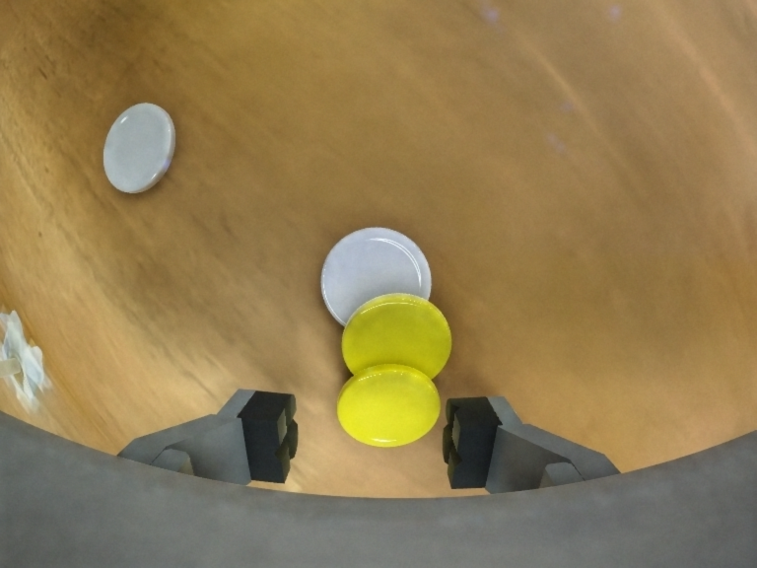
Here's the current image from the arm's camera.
For the fingers to point straight at the white disc at <143, 125>, how much horizontal and vertical travel is needed? Left by 7.2 centimeters / up by 8.4 centimeters.
I'd like the distance from the camera to the yellow disc at <410, 397>. 9.7 centimeters.
How far past the fingertips, in the pointing direction, is the white disc at <143, 125>? 1.2 centimeters.
Along the line the hand is pointing, how far ahead of the fingertips does the surface at <266, 309> lie? 1.5 centimeters.
